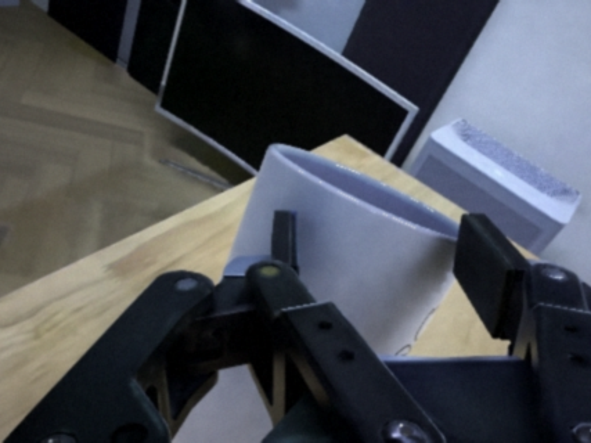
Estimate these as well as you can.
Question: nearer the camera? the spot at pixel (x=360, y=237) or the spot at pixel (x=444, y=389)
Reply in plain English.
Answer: Depth-wise, of the spot at pixel (x=360, y=237) and the spot at pixel (x=444, y=389), the nearer is the spot at pixel (x=444, y=389).

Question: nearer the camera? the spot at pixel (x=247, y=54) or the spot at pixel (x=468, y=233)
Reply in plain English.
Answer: Depth-wise, of the spot at pixel (x=247, y=54) and the spot at pixel (x=468, y=233), the nearer is the spot at pixel (x=468, y=233).

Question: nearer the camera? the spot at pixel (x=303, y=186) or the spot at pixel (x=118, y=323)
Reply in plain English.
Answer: Depth-wise, of the spot at pixel (x=303, y=186) and the spot at pixel (x=118, y=323), the nearer is the spot at pixel (x=118, y=323).

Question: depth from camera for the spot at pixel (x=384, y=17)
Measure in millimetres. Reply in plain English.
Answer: The distance between the lens and the spot at pixel (x=384, y=17) is 1444 millimetres.

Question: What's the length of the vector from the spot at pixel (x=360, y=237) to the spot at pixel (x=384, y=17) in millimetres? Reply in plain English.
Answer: The spot at pixel (x=384, y=17) lies at a distance from the spot at pixel (x=360, y=237) of about 1414 millimetres.

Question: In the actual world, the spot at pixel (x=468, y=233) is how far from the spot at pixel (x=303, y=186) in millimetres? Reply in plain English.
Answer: The straight-line distance between the spot at pixel (x=468, y=233) and the spot at pixel (x=303, y=186) is 51 millimetres.

